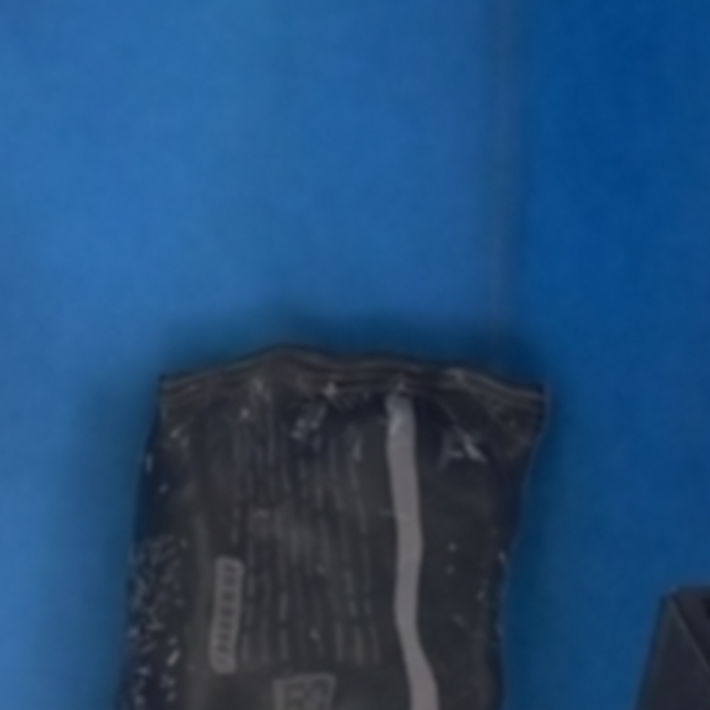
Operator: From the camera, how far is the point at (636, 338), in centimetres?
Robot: The depth is 20.1 cm.
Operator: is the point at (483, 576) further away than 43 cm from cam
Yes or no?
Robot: No
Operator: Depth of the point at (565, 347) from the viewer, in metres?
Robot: Approximately 0.217 m.
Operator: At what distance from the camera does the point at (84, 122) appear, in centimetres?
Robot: 20.2 cm or so.
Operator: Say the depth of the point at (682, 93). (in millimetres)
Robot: Depth: 188 mm.
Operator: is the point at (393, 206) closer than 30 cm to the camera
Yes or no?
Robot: Yes
